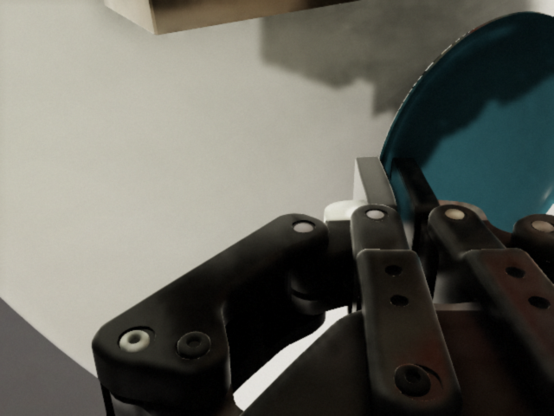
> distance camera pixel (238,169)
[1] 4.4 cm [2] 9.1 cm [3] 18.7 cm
[3]
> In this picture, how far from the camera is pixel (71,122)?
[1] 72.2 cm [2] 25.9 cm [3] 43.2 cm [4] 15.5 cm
[4]
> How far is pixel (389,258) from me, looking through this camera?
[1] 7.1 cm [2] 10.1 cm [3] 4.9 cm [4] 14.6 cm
[2]
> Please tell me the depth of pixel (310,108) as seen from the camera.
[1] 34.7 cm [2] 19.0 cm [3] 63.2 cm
[2]
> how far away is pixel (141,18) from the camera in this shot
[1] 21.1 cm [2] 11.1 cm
[2]
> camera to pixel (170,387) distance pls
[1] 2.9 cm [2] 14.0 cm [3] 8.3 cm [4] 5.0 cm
[3]
